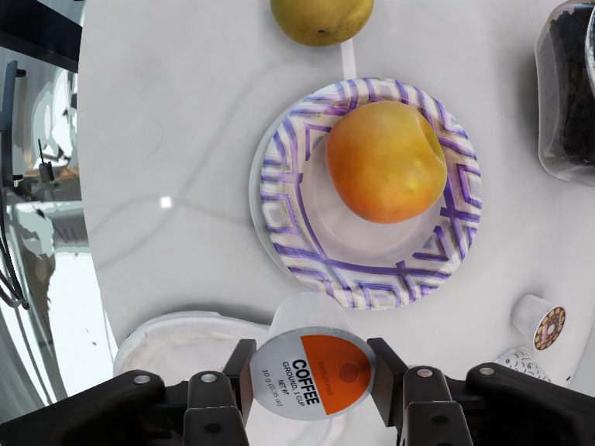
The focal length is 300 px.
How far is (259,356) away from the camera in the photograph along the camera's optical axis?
9.7cm

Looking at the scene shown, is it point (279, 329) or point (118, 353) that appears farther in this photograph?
point (118, 353)

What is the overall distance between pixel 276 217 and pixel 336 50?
0.13 meters

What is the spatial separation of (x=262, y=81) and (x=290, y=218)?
0.330 ft

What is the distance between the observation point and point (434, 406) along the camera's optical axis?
4.8 cm

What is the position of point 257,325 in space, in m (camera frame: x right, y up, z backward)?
(-0.029, -0.075, -0.206)

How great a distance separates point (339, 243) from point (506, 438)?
167 millimetres

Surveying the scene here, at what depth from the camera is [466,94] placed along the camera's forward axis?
0.20 m

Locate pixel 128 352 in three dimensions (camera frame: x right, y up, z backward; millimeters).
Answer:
(-143, -110, -206)

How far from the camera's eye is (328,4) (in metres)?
0.13

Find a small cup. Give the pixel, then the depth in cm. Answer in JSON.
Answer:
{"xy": [311, 343], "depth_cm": 9.6}

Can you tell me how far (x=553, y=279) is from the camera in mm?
230

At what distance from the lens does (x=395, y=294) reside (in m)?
0.19

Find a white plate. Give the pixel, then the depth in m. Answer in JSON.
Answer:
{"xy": [173, 314], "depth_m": 0.207}

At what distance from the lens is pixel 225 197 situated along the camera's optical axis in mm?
207

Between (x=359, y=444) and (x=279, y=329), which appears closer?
(x=279, y=329)

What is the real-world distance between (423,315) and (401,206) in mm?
132

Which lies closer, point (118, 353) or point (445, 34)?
point (445, 34)

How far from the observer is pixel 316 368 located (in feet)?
0.32
